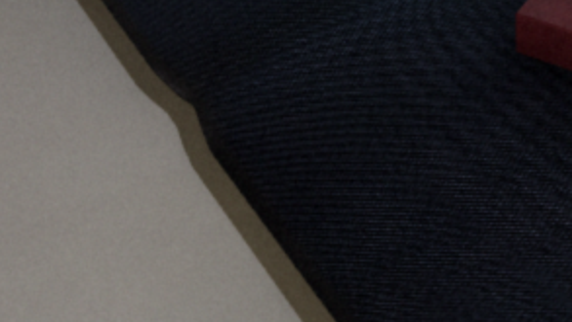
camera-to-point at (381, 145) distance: 22.8 cm
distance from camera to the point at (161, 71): 25.6 cm
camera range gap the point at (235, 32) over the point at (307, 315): 5.9 cm
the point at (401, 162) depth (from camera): 22.4 cm
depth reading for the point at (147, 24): 26.9 cm
